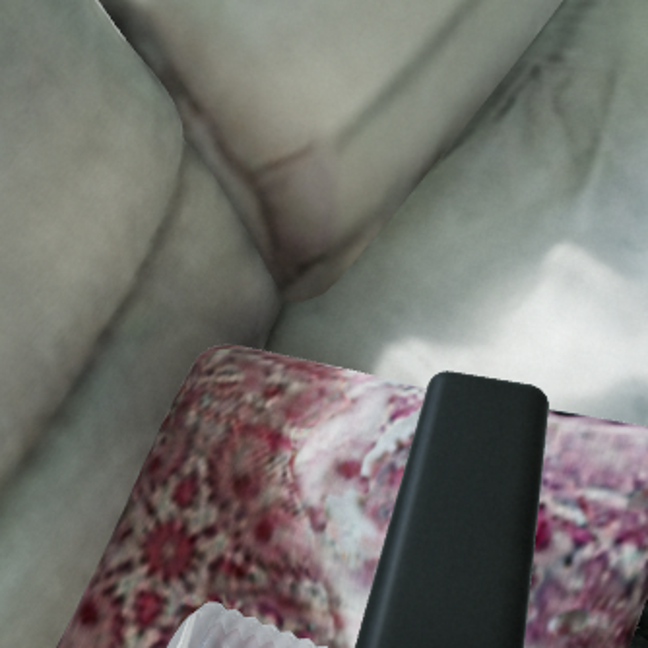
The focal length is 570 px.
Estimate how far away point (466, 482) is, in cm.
15.8
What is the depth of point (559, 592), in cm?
30.4
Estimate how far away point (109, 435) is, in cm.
41.6
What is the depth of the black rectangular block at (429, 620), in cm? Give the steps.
True span ≈ 3.9 cm
Endpoints: (363, 613), (525, 631)
Apparent span = √((525 - 363)² + (631 - 613)²) = 163 px
Distance = focal length × true span / apparent span = 570 × 3.9 / 163 = 13.6 cm
